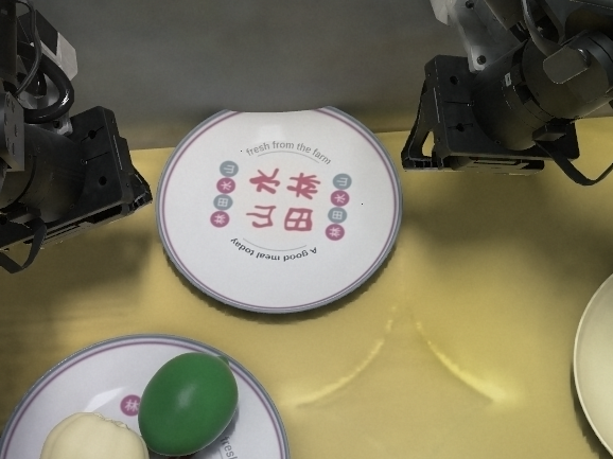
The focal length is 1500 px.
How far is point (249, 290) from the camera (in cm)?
106.7
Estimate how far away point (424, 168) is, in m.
0.97
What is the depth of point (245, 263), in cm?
108.2
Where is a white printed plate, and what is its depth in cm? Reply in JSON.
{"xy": [295, 232], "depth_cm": 109.4}
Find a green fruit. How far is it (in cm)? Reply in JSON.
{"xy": [188, 409], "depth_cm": 96.9}
